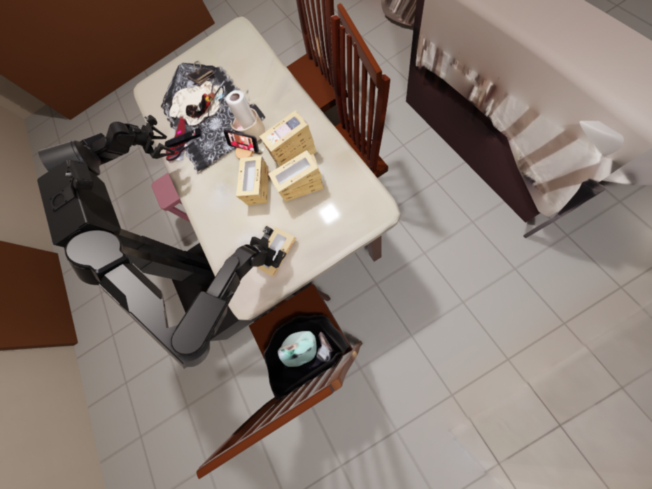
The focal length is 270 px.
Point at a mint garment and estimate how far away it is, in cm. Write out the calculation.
Location: (303, 346)
Opposite edges: (278, 357), (315, 340)
Span in the image = sqrt((315 - 278)^2 + (357 - 340)^2) = 41 px
True span: about 16.4 cm
Distance = focal length * true span / span in the image = 270 * 16.4 / 41 = 108.0 cm
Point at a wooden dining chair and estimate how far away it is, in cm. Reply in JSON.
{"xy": [265, 326], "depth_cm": 140.7}
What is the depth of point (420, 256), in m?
1.77
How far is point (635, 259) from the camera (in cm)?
153.3
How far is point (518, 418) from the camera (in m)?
1.44
